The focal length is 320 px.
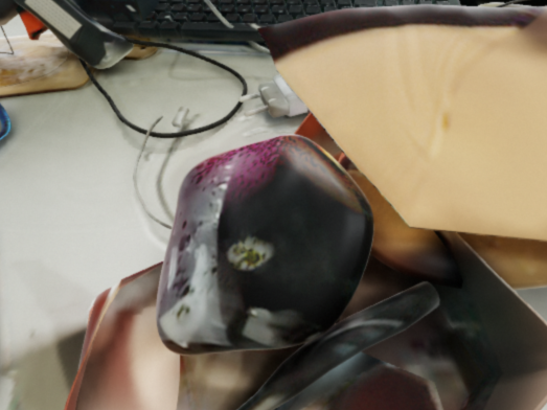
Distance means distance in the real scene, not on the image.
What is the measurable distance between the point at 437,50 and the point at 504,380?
13.8 centimetres

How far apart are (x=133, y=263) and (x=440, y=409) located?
0.569ft

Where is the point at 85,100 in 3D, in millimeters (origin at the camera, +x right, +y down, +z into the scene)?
(-160, -85, 311)

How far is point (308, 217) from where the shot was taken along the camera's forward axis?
118 mm

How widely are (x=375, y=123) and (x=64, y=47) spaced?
36.3cm

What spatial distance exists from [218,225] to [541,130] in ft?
0.45

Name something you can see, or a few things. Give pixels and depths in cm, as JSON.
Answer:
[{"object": "rounded glossy packet", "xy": [223, 272], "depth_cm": 12.0}]

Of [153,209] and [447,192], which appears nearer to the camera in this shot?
[447,192]

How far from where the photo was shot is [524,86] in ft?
0.43

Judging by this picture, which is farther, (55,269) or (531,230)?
(55,269)

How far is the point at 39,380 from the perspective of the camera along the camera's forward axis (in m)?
0.16

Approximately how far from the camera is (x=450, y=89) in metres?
0.13

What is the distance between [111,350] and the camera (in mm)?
157

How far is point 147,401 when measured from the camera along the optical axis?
0.455 ft

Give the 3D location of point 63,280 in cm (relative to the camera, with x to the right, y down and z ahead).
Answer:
(-11.6, 4.7, 19.1)

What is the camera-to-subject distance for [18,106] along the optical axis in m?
0.31

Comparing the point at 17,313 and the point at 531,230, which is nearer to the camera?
the point at 531,230

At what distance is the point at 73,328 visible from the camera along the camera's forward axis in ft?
0.56
